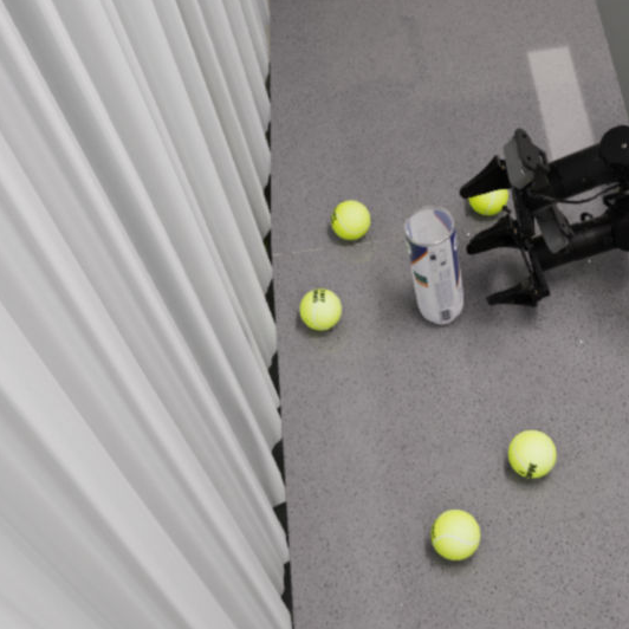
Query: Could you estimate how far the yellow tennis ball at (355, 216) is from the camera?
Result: approximately 1.73 meters
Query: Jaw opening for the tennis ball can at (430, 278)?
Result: approximately 0.07 meters
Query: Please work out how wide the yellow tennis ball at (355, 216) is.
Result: approximately 0.07 meters
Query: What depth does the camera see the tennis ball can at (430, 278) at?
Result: approximately 1.54 meters
